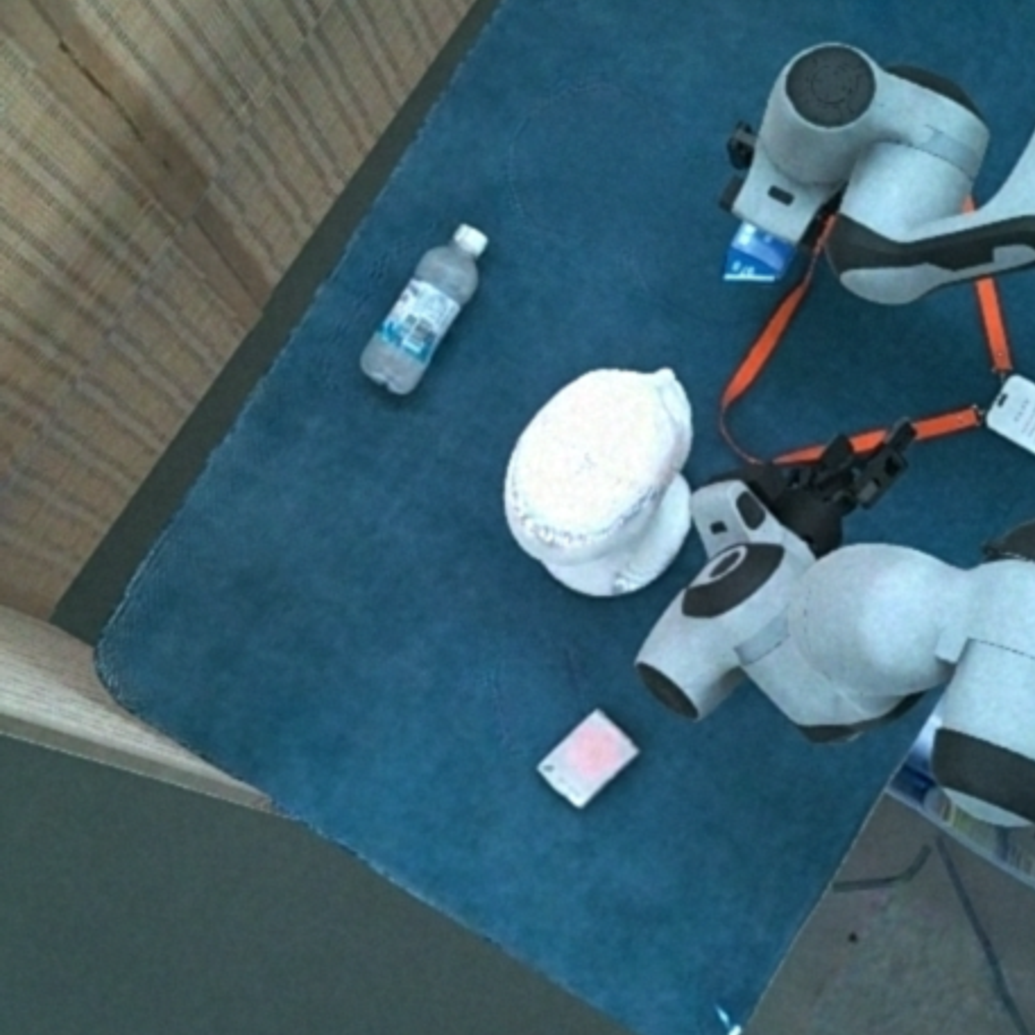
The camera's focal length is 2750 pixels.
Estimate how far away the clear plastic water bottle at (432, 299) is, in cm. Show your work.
Actual span ≈ 15.5 cm
Endpoints: (379, 384), (466, 246)
Span in the image = sqrt((466 - 379)^2 + (384 - 246)^2) = 163 px
Depth = focal length * actual span / span in the image = 2750 * 15.5 / 163 = 261.5 cm
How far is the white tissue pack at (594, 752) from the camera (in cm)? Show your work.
Actual span ≈ 7.9 cm
Endpoints: (557, 790), (617, 729)
Span in the image = sqrt((617 - 557)^2 + (790 - 729)^2) = 86 px
Depth = focal length * actual span / span in the image = 2750 * 7.9 / 86 = 252.6 cm
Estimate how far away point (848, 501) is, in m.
2.370
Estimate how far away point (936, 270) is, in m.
2.154
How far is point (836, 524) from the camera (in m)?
2.367
